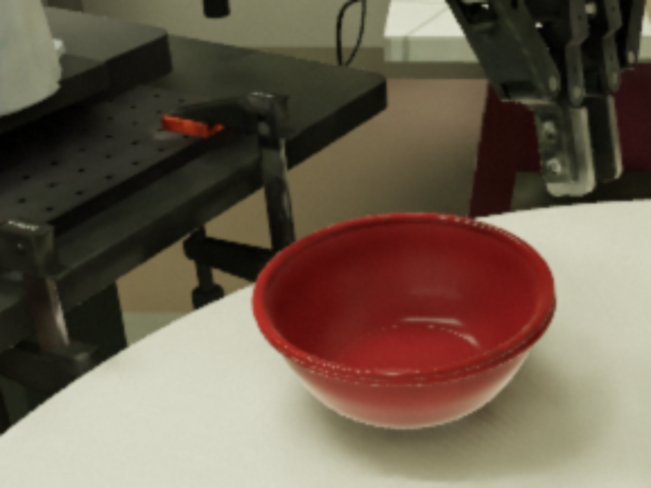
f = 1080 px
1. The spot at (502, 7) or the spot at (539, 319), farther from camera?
Of the spot at (502, 7) and the spot at (539, 319), the one sitting further away is the spot at (539, 319).
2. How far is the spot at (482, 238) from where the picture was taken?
The distance from the camera to the spot at (482, 238) is 63.3 centimetres.
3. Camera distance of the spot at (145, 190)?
From the lens, the spot at (145, 190) is about 75.3 centimetres away.
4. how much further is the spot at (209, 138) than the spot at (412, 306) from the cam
Depth-wise, the spot at (209, 138) exceeds the spot at (412, 306) by 14.5 centimetres.
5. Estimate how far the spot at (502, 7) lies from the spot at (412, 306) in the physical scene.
The estimated distance from the spot at (502, 7) to the spot at (412, 306) is 29.0 centimetres.
